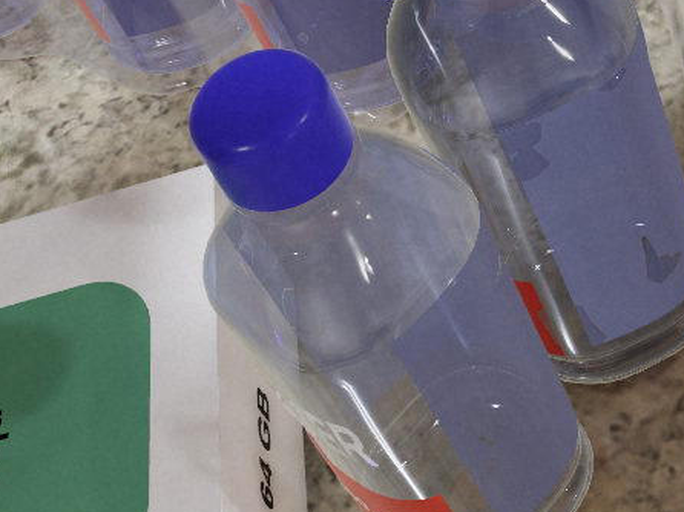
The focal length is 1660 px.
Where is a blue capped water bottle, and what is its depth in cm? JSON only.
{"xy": [425, 344], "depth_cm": 36.8}
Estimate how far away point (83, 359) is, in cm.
45.9
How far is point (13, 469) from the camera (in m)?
0.443
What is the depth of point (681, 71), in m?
0.554
